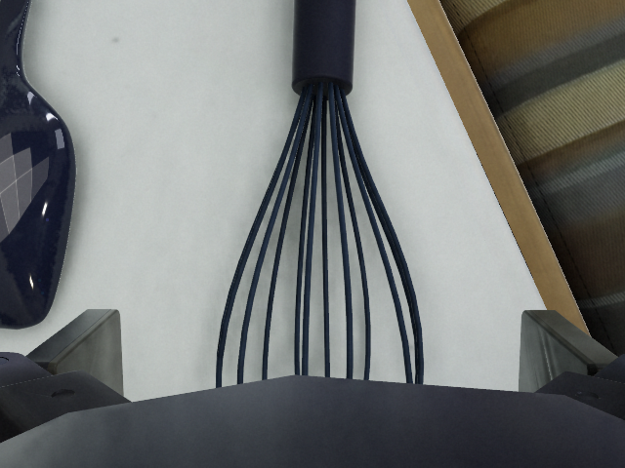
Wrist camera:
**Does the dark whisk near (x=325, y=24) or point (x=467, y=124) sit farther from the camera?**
point (x=467, y=124)

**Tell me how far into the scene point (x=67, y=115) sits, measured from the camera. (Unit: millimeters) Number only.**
253

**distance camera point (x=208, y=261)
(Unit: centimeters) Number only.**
25

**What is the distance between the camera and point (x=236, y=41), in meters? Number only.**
0.26

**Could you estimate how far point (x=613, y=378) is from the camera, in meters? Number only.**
0.10

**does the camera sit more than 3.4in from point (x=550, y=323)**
yes

